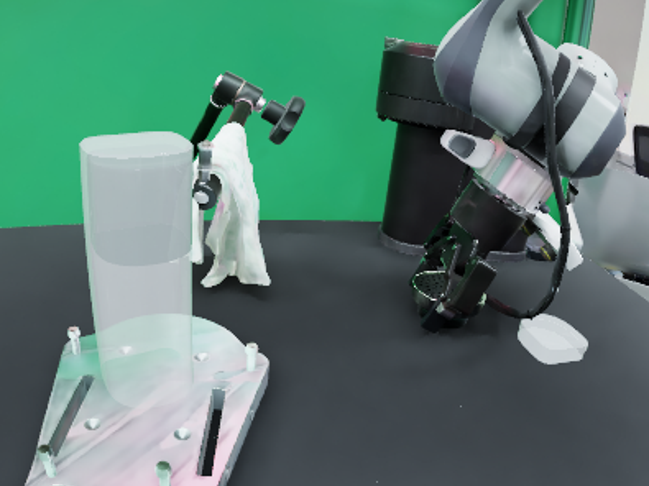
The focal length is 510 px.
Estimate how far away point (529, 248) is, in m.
0.800
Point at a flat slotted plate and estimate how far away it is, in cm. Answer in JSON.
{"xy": [79, 445], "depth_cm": 33.5}
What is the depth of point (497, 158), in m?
0.480
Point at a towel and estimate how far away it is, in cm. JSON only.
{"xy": [237, 196], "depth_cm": 51.0}
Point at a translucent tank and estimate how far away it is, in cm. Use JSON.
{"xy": [145, 265], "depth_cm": 32.3}
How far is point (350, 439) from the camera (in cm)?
40.5
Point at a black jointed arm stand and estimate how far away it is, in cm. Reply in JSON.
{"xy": [232, 87], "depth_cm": 59.9}
